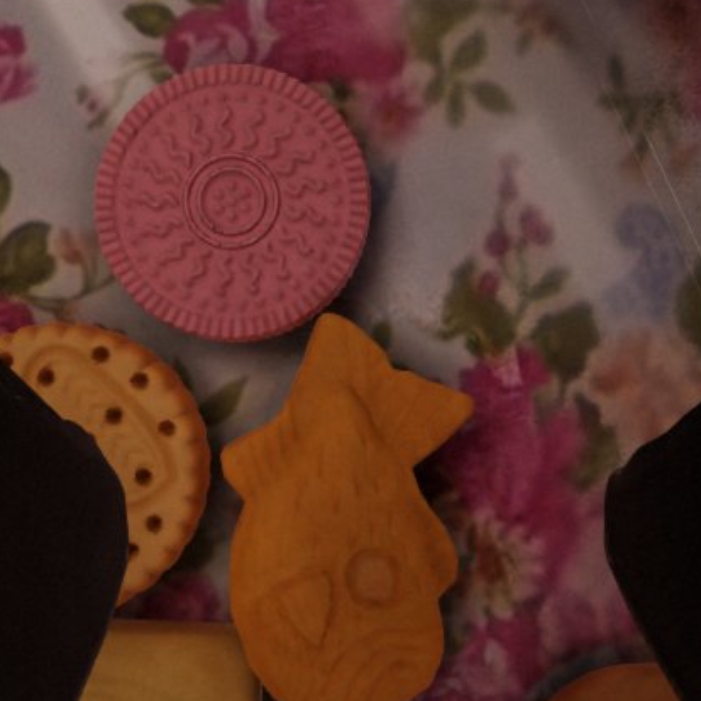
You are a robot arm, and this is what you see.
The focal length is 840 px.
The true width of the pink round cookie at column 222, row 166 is 2 inches.
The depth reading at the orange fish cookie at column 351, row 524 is 5 inches.
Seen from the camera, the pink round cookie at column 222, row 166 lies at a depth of 5 inches.
